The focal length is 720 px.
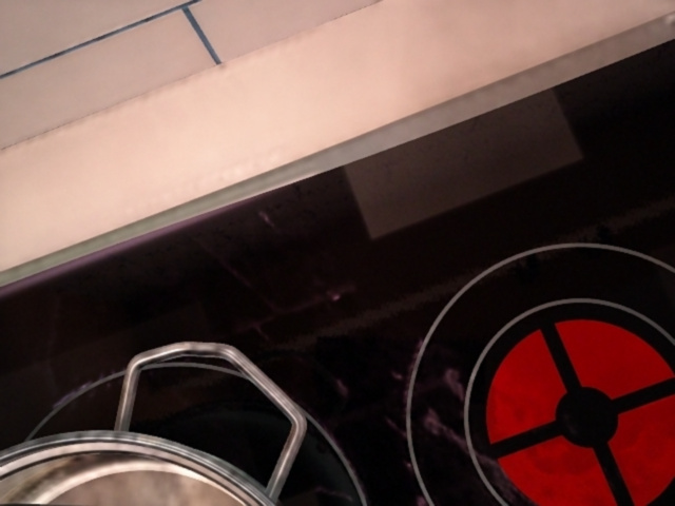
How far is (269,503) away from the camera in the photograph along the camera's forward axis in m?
0.13

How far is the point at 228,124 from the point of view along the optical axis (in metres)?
0.21

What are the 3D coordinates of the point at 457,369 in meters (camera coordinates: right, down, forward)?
(0.031, 0.031, 0.190)

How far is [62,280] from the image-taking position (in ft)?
0.67

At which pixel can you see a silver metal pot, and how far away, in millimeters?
(173,466), 162 millimeters

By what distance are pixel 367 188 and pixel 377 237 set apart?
14 mm

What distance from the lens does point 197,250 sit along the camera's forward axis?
201 millimetres

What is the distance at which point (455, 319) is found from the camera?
0.630 ft

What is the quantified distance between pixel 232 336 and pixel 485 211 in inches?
3.01

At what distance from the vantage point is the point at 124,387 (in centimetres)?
14.0

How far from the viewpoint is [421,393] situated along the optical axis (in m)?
0.19

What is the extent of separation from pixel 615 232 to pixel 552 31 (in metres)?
0.06

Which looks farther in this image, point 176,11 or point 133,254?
point 133,254

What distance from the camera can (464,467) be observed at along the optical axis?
7.34 inches

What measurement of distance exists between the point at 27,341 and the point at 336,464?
0.302 feet

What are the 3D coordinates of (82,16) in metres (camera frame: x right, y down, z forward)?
(-0.059, -0.055, 0.167)
